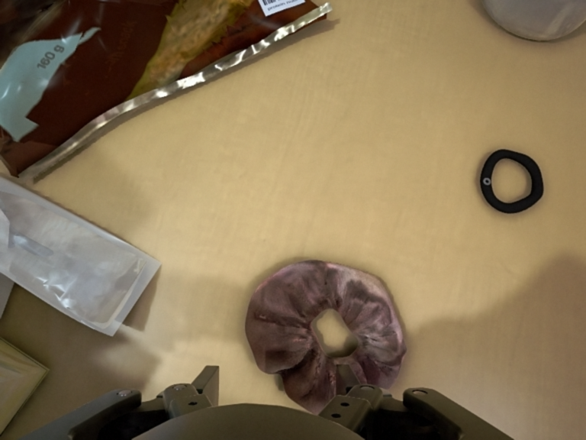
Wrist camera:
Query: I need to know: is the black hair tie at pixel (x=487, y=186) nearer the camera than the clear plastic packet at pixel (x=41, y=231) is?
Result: no
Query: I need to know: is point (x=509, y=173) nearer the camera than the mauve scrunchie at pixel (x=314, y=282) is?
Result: no
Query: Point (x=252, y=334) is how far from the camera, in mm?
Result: 233 millimetres
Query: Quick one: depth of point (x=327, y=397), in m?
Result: 0.22 metres
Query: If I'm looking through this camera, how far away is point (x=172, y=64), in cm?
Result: 28 centimetres
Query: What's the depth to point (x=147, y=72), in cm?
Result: 28 centimetres
